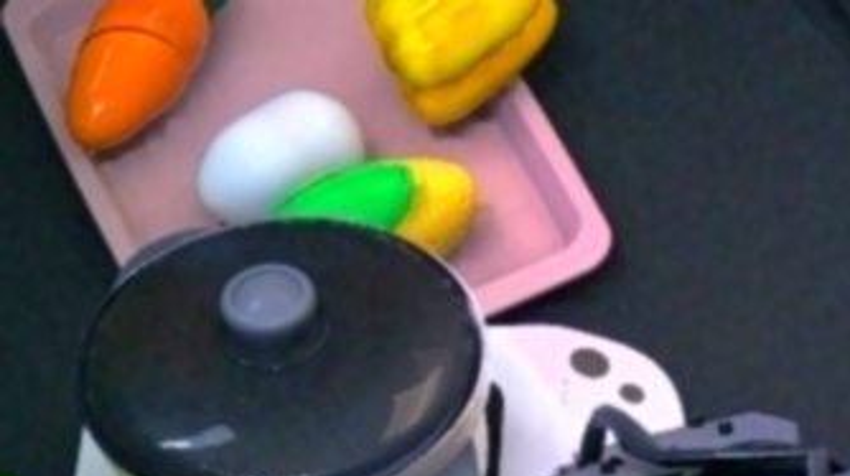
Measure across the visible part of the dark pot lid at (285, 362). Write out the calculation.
Real span ≈ 11.6 cm
Opposite edges: (76, 362), (480, 362)
Apparent span = 480 - 76 = 404 px
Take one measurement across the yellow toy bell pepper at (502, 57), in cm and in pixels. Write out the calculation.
Real span ≈ 5.4 cm
Opposite edges: (412, 109), (551, 30)
Apparent span = sqrt((551 - 412)^2 + (109 - 30)^2) = 160 px
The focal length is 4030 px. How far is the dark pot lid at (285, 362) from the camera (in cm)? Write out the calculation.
Distance from the camera = focal length * real span / apparent span = 4030 * 11.6 / 404 = 115.7 cm
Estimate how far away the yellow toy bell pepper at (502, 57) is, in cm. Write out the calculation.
Distance from the camera = focal length * real span / apparent span = 4030 * 5.4 / 160 = 136.0 cm
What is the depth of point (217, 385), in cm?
113.5
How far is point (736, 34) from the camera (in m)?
1.40
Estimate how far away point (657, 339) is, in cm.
129.5
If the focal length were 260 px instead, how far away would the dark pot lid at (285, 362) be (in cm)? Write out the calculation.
Distance from the camera = focal length * real span / apparent span = 260 * 11.6 / 404 = 7.5 cm
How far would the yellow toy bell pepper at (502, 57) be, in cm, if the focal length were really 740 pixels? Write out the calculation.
Distance from the camera = focal length * real span / apparent span = 740 * 5.4 / 160 = 25.0 cm
